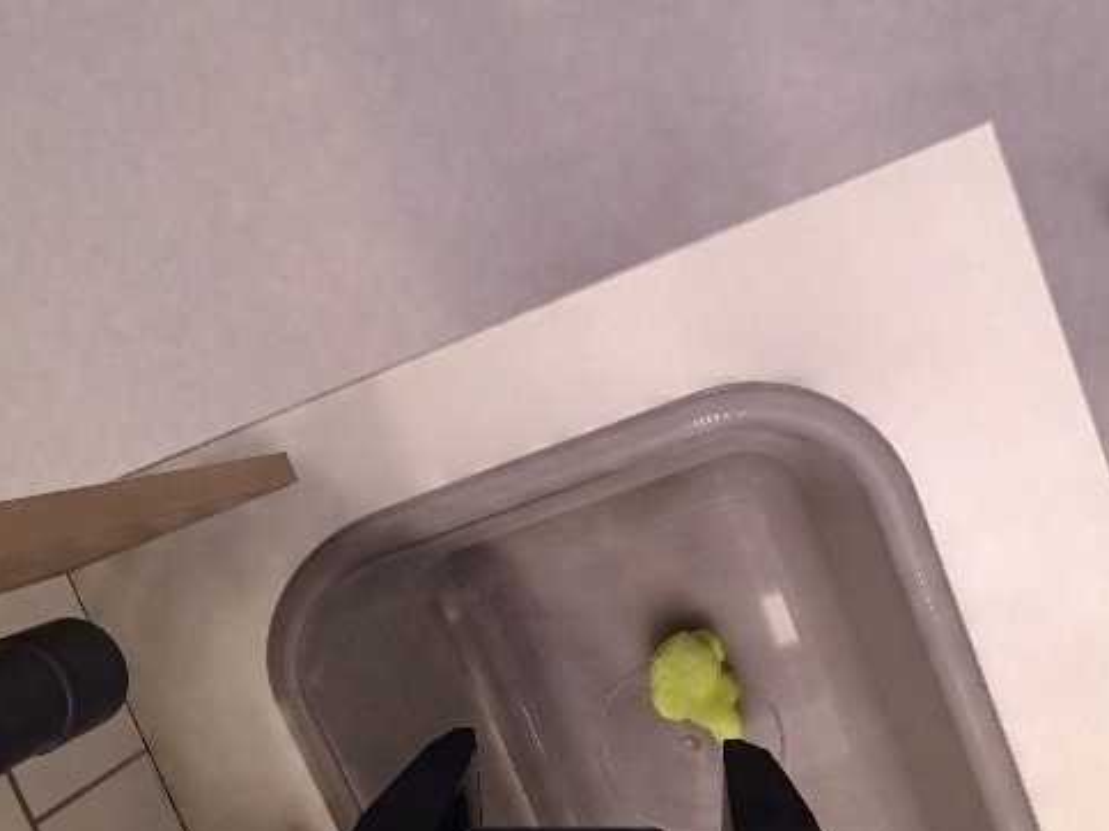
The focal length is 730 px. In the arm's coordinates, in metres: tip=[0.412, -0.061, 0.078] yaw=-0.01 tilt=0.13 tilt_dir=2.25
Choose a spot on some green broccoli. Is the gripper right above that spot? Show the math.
Green broccoli: pixel (673, 685)
Going straight down, the gripper lands at: (641, 631)
Offset right in the image ≈ 0.013 m
Offset up in the image ≈ -0.009 m
Image right, in the arm's axes = (cos(yaw), sin(yaw)) = (cos(-0.01), sin(-0.01)) = (1.000, -0.010)
Image up, in the arm's axes = (-sin(yaw), cos(yaw)) = (0.010, 1.000)
Move = offset right × image right + offset up × image up = 0.013 × (1.000, -0.010) + (-0.009) × (0.010, 1.000) = (0.013, -0.009) m
Target = tip + move = (0.412, -0.061) + (0.013, -0.009) = (0.425, -0.070) m
Length of the move = √(0.013² + (-0.009)²) = 0.016 m
Lined up (within 0.02 m)? 0.016 < 0.02, so yes
